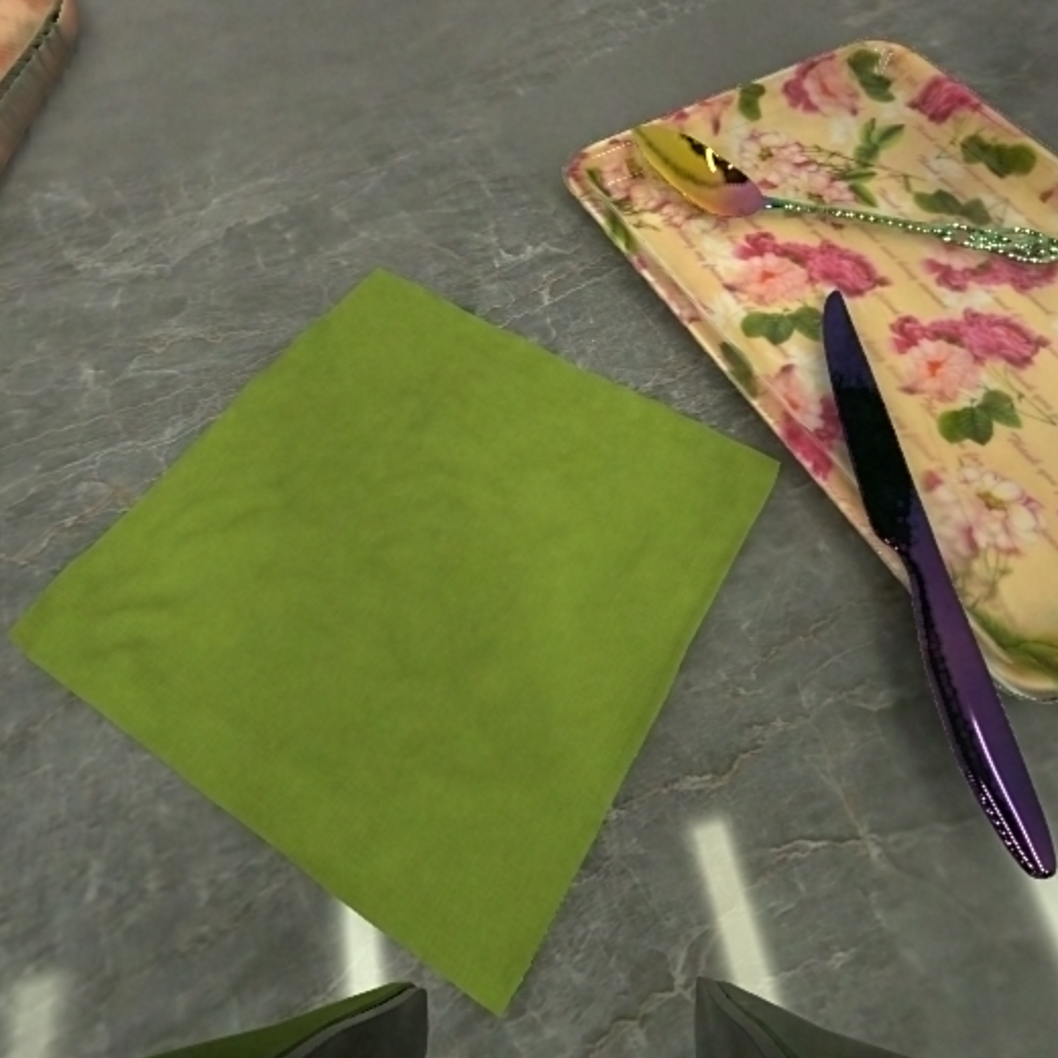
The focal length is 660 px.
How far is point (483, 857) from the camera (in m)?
0.198
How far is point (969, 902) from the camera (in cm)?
19.5
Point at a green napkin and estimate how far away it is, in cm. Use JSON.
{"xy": [505, 648], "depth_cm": 22.5}
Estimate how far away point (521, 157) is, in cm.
34.0
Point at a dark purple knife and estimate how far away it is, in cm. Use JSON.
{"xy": [884, 503], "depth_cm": 23.2}
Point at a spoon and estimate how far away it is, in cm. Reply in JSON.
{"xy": [688, 163], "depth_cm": 31.7}
